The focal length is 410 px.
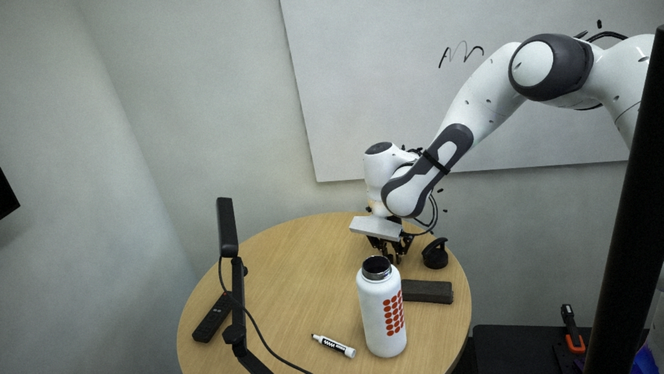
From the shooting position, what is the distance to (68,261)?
1118 mm

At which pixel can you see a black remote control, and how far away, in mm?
(225, 304), 1088 mm

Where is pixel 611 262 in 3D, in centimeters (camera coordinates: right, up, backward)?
(17.9, -4.9, -26.3)

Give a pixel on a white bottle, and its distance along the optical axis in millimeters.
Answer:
(382, 284), 804 millimeters

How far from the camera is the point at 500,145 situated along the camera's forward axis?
122.8cm

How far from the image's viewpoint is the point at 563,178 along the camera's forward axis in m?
1.27

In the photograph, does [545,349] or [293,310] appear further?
[293,310]

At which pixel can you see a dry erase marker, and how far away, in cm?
(324, 340), 94.5 cm

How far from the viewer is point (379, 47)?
1.13 meters

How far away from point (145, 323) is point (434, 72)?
1246 millimetres

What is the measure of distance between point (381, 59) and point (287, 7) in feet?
0.96

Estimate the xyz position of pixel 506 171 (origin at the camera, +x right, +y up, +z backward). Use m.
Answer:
(0.548, 0.050, -1.283)

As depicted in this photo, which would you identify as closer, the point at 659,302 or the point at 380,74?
the point at 659,302

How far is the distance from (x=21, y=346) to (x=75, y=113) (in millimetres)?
622

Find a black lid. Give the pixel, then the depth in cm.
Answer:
[432,261], 110.9 cm

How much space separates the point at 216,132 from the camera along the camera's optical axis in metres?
1.36

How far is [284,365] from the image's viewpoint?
3.030ft

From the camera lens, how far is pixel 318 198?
144.0 centimetres

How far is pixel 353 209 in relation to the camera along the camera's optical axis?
144.4 cm

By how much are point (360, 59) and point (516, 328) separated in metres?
0.79

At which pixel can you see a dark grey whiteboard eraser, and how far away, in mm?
[422,291], 1013 mm
